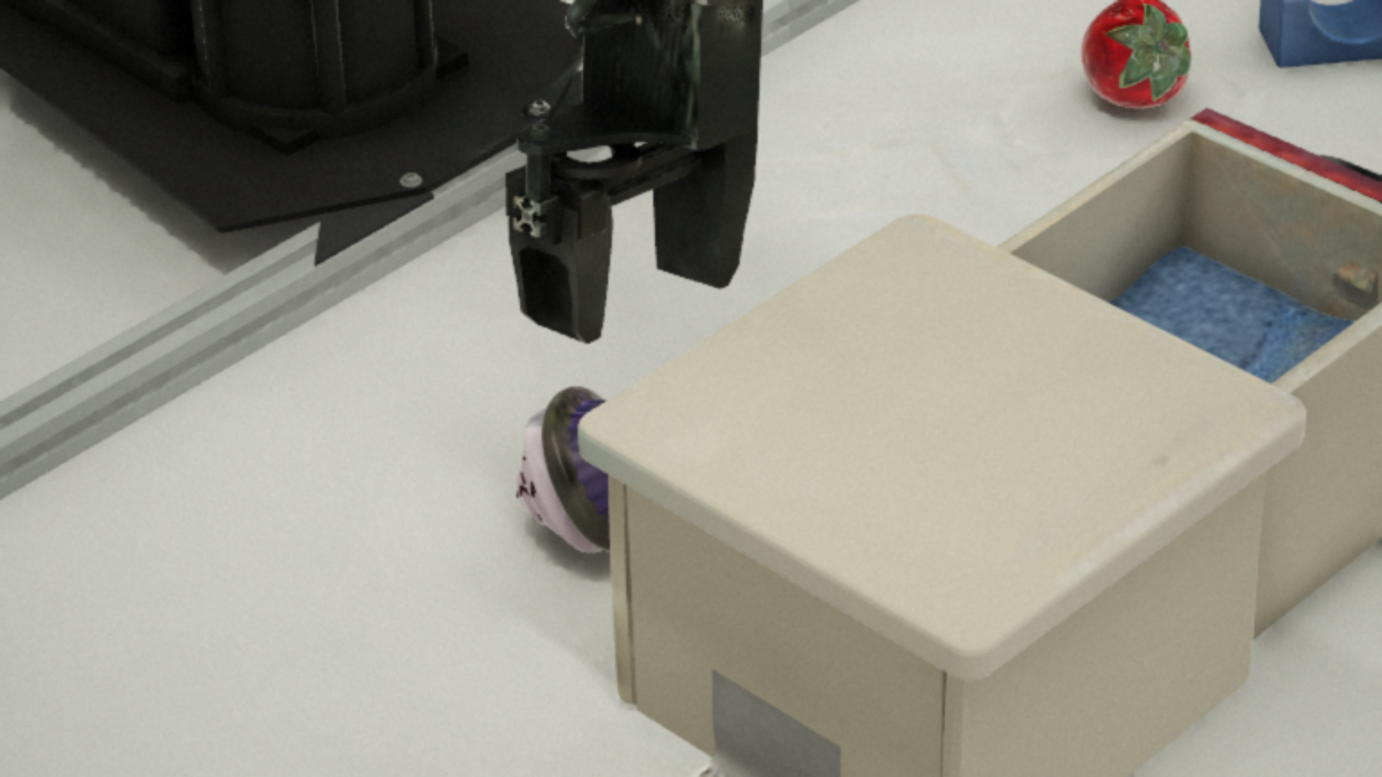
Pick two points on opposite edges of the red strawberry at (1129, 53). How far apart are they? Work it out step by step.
True size ≈ 4.0 cm
Edge pixels: (1079, 53), (1190, 53)
Size in the image = 1190 - 1079 = 111 px
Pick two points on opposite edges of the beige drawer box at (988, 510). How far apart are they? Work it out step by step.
True size ≈ 19.7 cm
Edge pixels: (579, 448), (1257, 552)
Size in the image = √((1257 - 579)² + (552 - 448)²) = 686 px
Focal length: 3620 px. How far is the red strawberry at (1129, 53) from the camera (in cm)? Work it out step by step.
Depth = focal length · true size / size in the image = 3620 · 4.0 / 111 = 130.5 cm
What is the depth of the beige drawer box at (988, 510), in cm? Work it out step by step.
Depth = focal length · true size / size in the image = 3620 · 19.7 / 686 = 104.0 cm
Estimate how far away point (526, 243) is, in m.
1.054
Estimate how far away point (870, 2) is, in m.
1.407
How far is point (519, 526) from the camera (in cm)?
114.7
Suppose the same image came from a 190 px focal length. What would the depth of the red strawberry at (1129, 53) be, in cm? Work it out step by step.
Depth = focal length · true size / size in the image = 190 · 4.0 / 111 = 6.8 cm
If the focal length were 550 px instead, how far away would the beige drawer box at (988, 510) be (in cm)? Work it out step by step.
Depth = focal length · true size / size in the image = 550 · 19.7 / 686 = 15.8 cm
